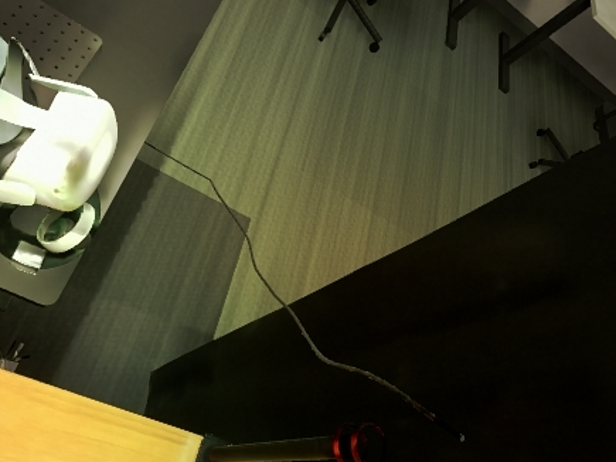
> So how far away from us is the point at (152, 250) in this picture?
It's 1798 mm away.
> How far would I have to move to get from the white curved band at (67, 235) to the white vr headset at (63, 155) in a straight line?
About 122 mm.
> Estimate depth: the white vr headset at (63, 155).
It's roughly 635 mm from the lens.
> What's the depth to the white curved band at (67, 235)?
Roughly 701 mm from the viewpoint.
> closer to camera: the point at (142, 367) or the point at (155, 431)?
The point at (155, 431) is closer.
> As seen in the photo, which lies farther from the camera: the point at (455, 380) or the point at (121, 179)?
The point at (121, 179) lies farther out.
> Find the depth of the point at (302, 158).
Approximately 2353 mm.
